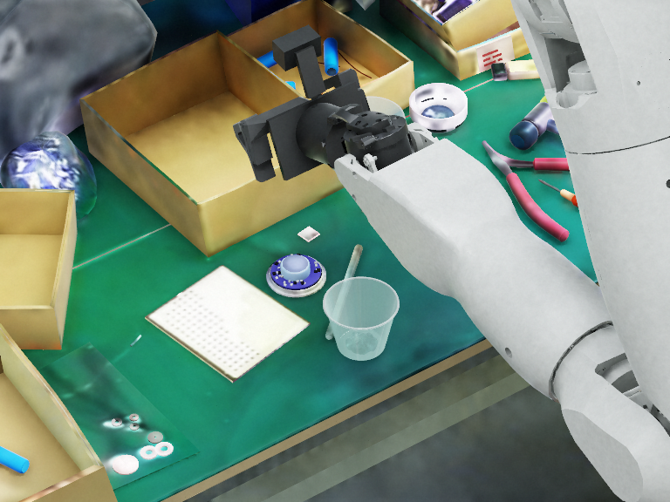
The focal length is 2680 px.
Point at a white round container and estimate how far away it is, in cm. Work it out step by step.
Position in the image: (432, 105)
Edges: (409, 108), (467, 108)
Apparent size = 467 - 409 = 58 px
Actual size ≈ 6.4 cm
Distance = focal length × actual size / apparent size = 2680 × 6.4 / 58 = 295.7 cm
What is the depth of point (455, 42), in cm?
302.7
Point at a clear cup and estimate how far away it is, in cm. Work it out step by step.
Position in the image: (357, 301)
Edges: (342, 353), (370, 277)
Apparent size = √((370 - 342)² + (353 - 277)²) = 81 px
Actual size ≈ 8.2 cm
Distance = focal length × actual size / apparent size = 2680 × 8.2 / 81 = 271.3 cm
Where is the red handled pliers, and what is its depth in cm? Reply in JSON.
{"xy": [517, 192], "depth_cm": 288.0}
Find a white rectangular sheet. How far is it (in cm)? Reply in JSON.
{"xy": [227, 311], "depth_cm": 276.1}
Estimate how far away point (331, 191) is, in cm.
289.8
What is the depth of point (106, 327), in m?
2.750
